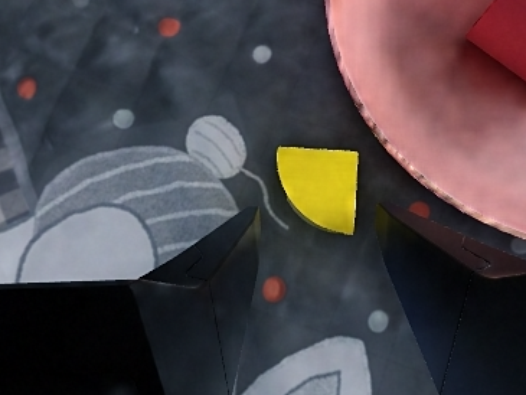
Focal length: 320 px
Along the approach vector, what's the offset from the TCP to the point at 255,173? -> About 1.2 in.
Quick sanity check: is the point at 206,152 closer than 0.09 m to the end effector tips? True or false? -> True.
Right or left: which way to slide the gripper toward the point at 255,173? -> Left!
